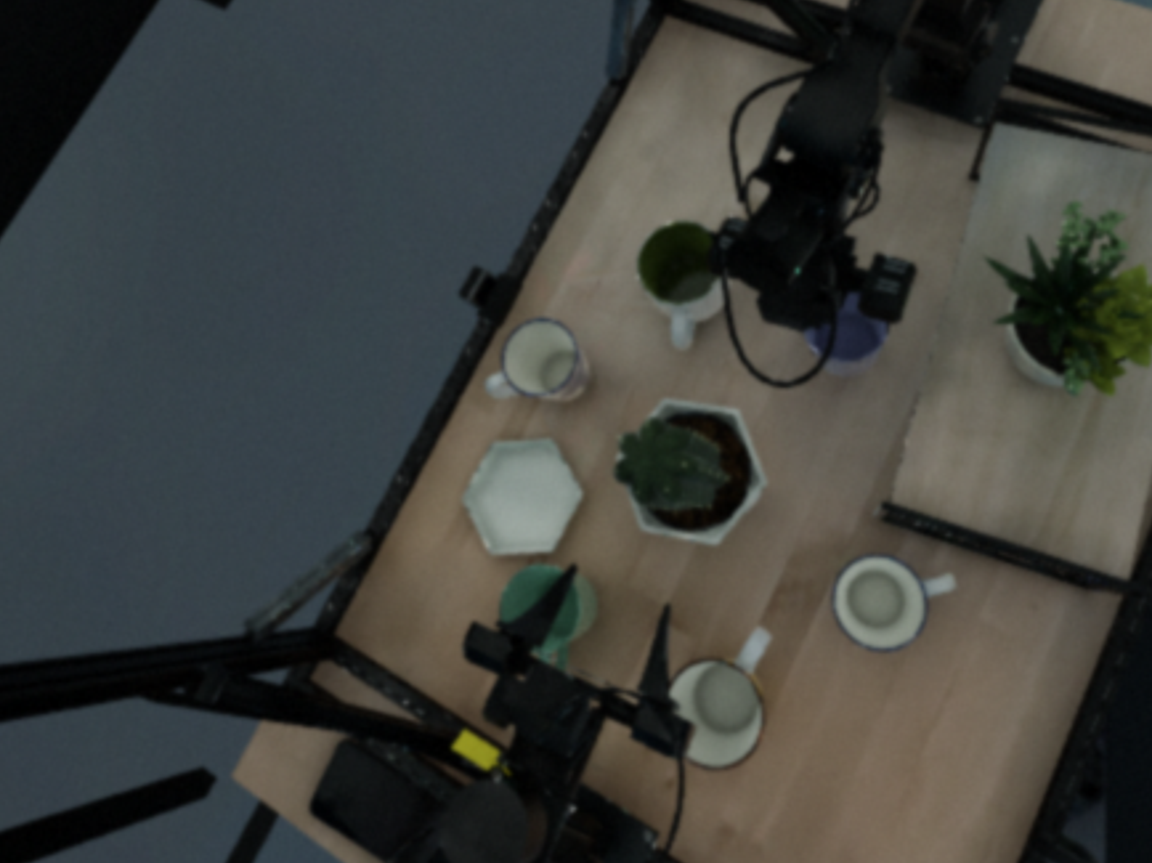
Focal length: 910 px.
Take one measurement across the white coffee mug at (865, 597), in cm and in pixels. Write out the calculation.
Real size ≈ 8.6 cm
Edges: (833, 588), (925, 616)
Apparent size = sqrt((925 - 833)^2 + (616 - 588)^2) = 96 px
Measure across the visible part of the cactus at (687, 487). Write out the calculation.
Real size ≈ 13.2 cm
Edges: (679, 538), (702, 403)
Apparent size = sqrt((702 - 679)^2 + (538 - 403)^2) = 137 px
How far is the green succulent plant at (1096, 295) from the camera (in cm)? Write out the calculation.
Real size ≈ 12.6 cm
Edges: (1008, 348), (1146, 266)
Apparent size = sqrt((1146 - 1008)^2 + (348 - 266)^2) = 161 px
Distance from the camera = focal length * real size / apparent size = 910 * 12.6 / 161 = 71.2 cm
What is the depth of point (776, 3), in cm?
103.1
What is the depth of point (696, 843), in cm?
91.4
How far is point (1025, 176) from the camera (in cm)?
87.9
